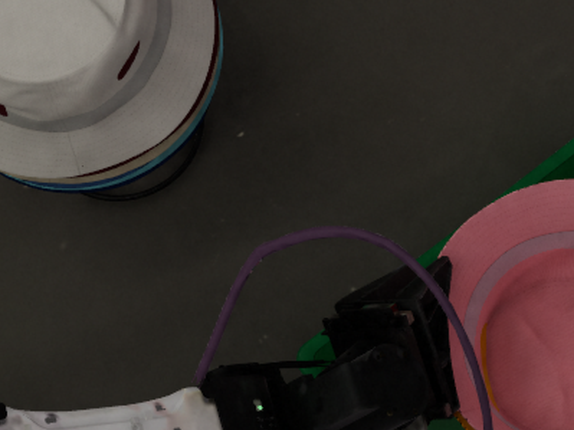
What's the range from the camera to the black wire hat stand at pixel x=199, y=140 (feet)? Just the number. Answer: 6.3
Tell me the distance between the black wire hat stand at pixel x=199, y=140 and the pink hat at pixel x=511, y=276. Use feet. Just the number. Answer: 1.0
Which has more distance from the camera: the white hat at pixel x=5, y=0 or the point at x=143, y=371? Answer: point at x=143, y=371
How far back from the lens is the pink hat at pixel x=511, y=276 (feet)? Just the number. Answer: 5.9
